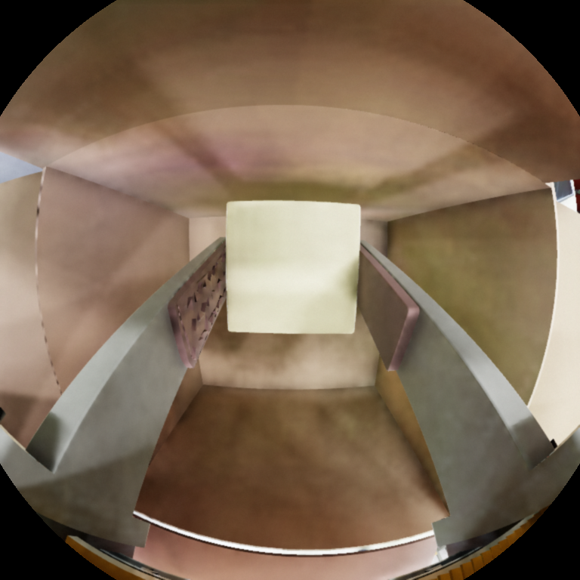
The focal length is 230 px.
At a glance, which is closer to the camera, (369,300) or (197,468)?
(369,300)

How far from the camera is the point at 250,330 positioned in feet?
0.283

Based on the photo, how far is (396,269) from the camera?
0.064m

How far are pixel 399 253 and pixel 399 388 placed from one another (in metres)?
0.090

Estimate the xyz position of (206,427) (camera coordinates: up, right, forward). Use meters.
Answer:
(-0.089, -0.054, 0.126)

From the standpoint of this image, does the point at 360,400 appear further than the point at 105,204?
Yes

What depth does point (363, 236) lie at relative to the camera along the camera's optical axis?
6.28 inches

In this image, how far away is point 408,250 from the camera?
12.7 centimetres

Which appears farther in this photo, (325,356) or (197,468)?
(325,356)

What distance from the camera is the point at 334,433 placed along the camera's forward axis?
0.126 m

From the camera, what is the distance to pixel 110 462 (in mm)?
20

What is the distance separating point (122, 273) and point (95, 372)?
7.8 cm

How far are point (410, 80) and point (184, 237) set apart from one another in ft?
0.524

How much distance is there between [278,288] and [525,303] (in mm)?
85

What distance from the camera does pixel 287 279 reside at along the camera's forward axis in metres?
0.083

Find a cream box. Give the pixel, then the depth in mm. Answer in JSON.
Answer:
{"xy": [290, 277], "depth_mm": 83}

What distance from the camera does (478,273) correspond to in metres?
0.067

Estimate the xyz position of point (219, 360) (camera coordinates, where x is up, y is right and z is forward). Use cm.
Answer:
(-5.7, -5.7, 17.5)
